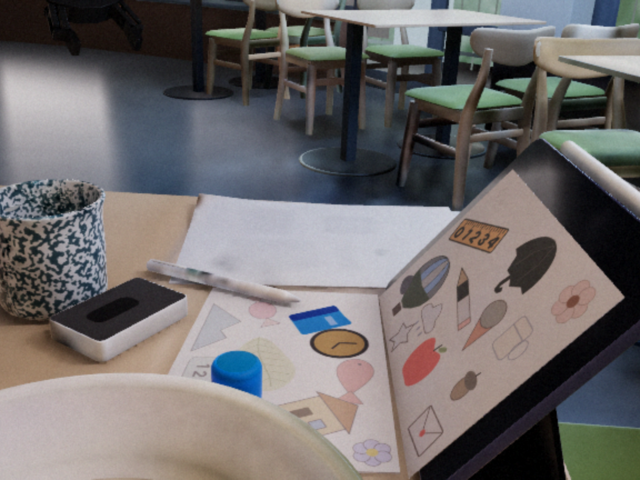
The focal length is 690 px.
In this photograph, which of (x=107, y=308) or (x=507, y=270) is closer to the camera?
(x=507, y=270)

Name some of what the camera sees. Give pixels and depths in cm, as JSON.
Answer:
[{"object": "small box", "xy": [132, 303], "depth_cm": 52.5}, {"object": "pen", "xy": [268, 291], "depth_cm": 56.6}, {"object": "leaning illustrated sheet", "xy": [505, 248], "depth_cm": 46.7}, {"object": "black tablet", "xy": [625, 241], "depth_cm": 37.0}]

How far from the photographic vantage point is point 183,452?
28.8 cm

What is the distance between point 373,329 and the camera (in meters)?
0.53

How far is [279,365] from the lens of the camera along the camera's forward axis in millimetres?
483

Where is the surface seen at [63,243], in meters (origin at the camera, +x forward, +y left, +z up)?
(0.507, 0.189, -0.003)

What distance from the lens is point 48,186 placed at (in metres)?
0.57

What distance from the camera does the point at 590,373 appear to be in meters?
0.33

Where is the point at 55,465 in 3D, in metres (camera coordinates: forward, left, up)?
(0.284, 0.110, -0.093)

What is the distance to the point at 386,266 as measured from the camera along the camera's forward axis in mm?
642

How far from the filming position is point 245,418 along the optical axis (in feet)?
0.92

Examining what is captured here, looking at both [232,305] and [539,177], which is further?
[232,305]

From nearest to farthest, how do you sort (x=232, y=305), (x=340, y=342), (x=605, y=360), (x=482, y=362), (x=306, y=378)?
(x=605, y=360)
(x=482, y=362)
(x=306, y=378)
(x=340, y=342)
(x=232, y=305)

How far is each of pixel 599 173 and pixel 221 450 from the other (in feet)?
0.96

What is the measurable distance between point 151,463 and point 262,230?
435mm

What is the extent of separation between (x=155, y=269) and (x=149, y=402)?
0.32 m

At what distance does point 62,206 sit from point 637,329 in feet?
1.47

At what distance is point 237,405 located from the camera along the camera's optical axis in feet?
0.93
